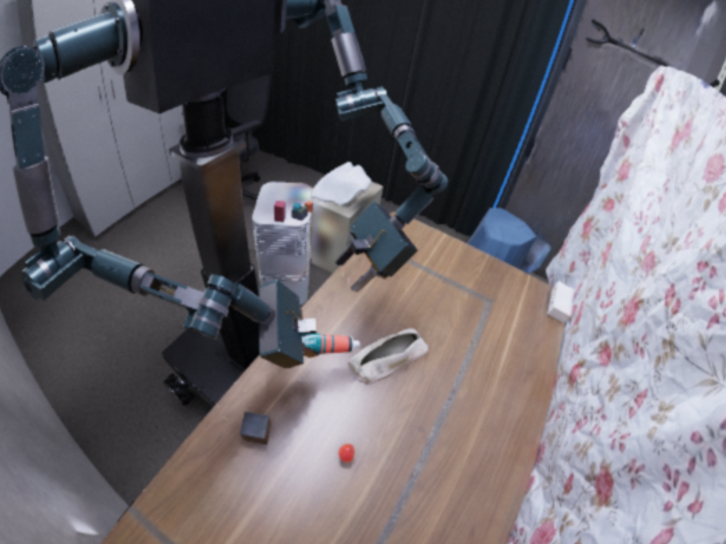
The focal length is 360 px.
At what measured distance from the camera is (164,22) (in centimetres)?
46.7

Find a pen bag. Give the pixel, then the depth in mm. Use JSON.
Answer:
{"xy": [388, 348], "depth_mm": 935}

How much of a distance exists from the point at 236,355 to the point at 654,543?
57.53 inches

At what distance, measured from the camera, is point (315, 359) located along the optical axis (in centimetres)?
88.9

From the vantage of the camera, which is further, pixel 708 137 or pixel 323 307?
pixel 323 307

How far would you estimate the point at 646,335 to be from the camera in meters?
0.491

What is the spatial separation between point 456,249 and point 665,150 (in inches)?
30.41

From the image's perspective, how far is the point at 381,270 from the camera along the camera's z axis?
0.747 metres

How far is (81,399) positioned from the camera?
144.3cm

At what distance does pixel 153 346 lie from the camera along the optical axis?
1.747m

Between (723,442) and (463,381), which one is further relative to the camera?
(463,381)

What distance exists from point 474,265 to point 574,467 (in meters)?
0.773

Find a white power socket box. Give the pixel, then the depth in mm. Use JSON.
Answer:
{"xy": [561, 298], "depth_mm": 1074}

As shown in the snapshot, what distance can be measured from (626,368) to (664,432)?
211 millimetres

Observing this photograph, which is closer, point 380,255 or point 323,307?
point 380,255

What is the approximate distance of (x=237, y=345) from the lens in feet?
4.338

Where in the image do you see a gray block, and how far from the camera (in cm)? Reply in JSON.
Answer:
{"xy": [258, 433], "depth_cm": 69.1}

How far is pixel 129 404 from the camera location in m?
1.495

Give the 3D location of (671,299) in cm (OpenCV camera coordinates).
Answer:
(50.1, 4.4, 43.8)

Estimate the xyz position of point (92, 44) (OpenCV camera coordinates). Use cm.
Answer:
(-45.5, -37.4, 39.9)
